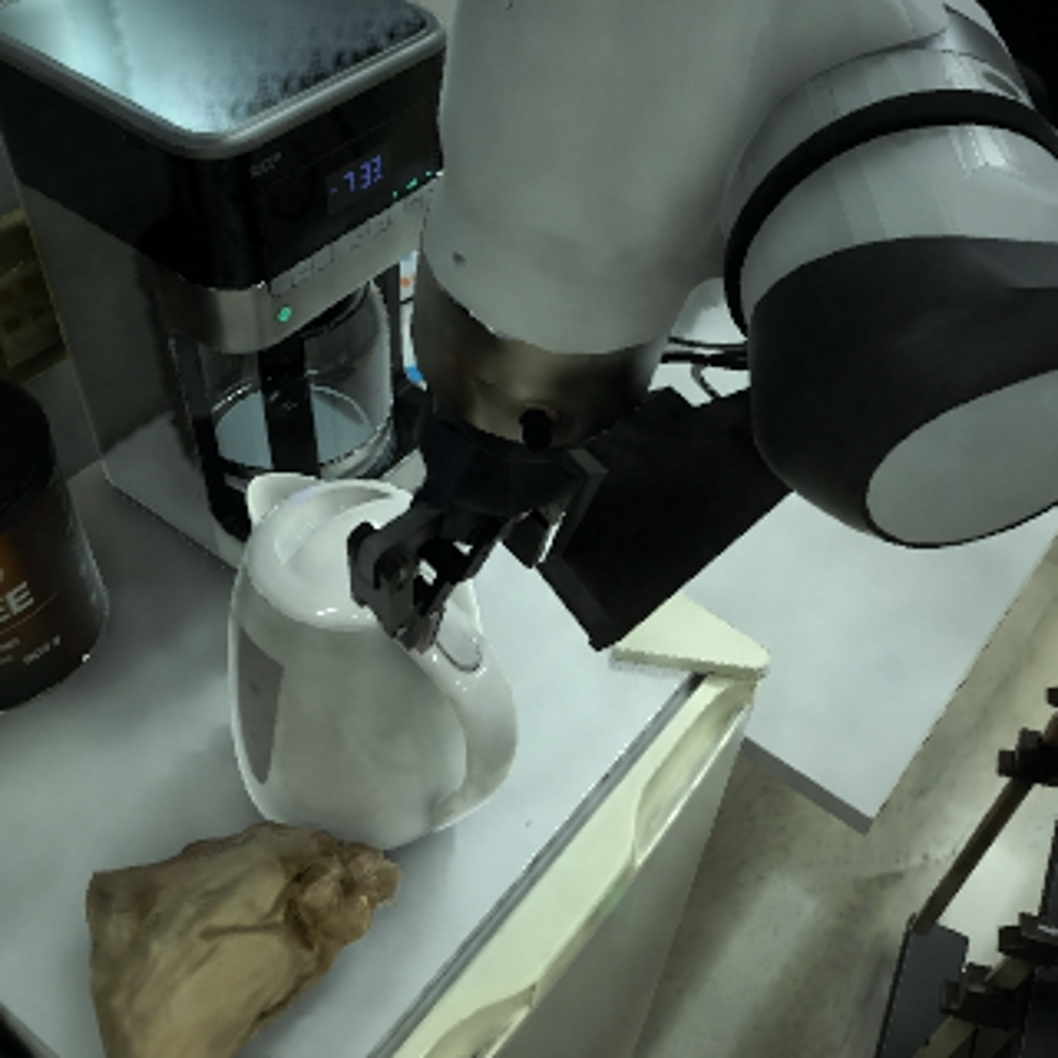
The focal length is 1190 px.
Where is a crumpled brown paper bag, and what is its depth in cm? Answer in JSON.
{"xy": [160, 937], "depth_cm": 62.4}
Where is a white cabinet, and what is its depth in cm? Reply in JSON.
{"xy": [613, 910], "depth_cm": 77.4}
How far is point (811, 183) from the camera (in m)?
0.31
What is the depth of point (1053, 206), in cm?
28.4
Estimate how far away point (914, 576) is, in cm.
111.3
